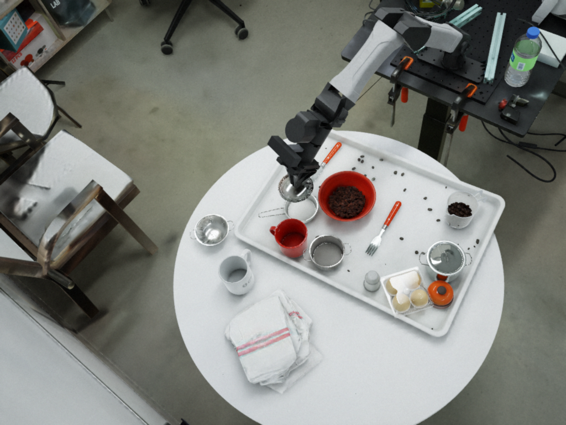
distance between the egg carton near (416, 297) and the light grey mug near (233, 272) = 51 centimeters
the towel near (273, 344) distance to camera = 136 centimeters
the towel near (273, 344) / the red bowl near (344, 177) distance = 53 centimeters
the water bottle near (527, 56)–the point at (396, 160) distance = 44 centimeters
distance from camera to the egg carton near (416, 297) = 138 centimeters
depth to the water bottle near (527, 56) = 143 centimeters
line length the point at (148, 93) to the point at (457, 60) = 177 centimeters
